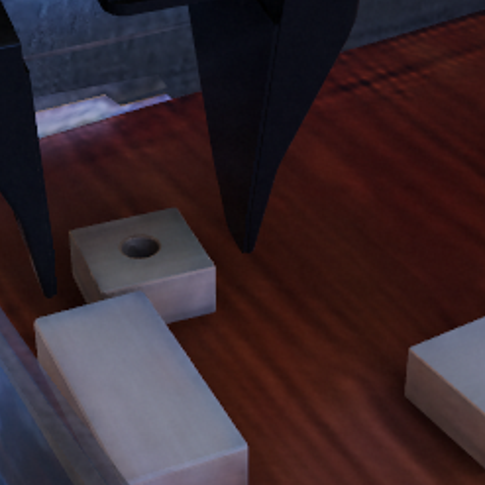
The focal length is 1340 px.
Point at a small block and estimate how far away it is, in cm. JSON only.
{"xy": [173, 269], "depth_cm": 33.8}
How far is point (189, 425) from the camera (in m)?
0.291
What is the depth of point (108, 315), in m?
0.325
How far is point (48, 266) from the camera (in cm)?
32.8
